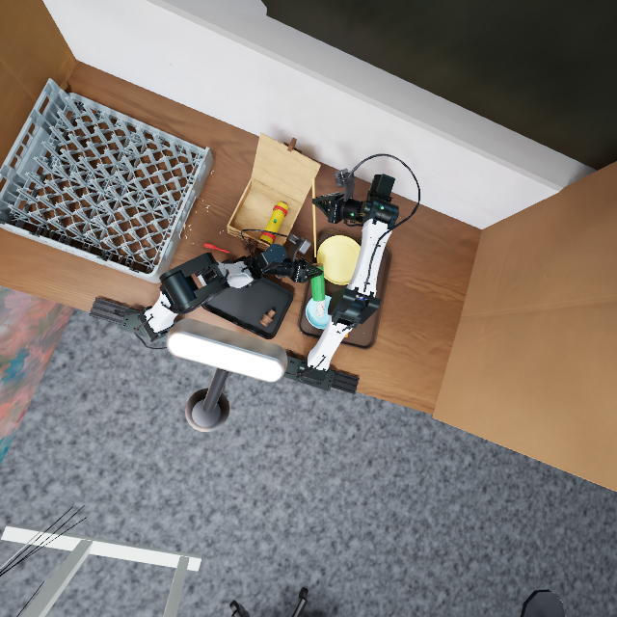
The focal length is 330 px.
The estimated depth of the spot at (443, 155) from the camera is 1026 millimeters.
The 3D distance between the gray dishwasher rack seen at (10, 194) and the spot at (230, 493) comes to 1625 millimeters.
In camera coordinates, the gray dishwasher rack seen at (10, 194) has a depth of 991 millimeters.
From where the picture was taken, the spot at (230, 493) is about 1774 millimeters away.
